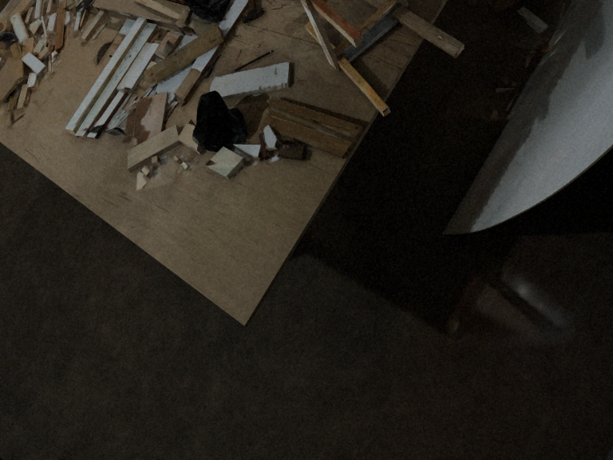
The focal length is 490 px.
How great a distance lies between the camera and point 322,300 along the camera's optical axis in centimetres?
216.3

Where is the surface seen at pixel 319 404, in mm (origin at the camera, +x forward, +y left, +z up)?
(2013, -54, -715)

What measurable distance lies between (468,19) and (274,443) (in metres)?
2.118

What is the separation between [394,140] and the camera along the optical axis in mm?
2289

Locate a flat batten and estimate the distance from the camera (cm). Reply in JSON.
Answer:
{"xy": [331, 142], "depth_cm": 153.1}

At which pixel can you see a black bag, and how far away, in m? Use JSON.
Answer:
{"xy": [209, 117], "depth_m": 1.647}

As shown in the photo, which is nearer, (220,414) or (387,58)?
(387,58)

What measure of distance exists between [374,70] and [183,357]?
1.586 meters

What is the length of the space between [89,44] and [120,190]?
0.870 meters

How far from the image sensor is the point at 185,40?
6.537ft

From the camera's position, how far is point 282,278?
2279 mm

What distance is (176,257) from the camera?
164.1 cm

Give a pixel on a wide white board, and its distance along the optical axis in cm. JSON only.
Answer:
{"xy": [277, 77], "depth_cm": 170.6}

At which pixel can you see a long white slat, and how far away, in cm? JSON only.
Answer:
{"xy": [134, 53], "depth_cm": 207.4}

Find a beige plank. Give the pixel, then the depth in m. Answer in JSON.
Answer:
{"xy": [160, 142], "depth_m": 1.824}

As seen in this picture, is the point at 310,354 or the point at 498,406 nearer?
the point at 498,406

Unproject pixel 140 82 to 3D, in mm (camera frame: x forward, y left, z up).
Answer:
(2022, 685, 606)

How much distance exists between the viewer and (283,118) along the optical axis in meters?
1.657

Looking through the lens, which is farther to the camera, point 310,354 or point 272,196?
point 310,354

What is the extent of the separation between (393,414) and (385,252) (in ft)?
2.146

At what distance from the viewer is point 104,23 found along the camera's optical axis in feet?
7.406

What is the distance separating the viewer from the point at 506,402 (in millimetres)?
1749
